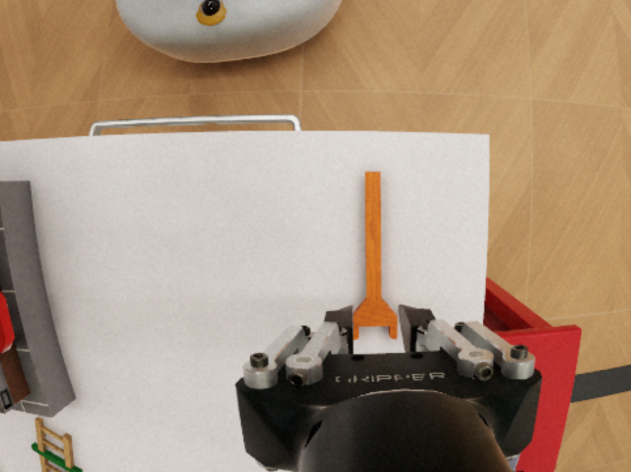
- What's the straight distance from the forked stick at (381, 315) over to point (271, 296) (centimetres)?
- 7.6 cm
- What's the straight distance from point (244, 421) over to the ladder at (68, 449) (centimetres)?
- 34.2 cm
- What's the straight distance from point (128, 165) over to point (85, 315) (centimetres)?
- 13.0 cm
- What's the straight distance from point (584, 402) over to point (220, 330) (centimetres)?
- 123.4 cm
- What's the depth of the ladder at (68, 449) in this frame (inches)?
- 12.8 in
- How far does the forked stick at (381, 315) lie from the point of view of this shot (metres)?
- 0.273 m
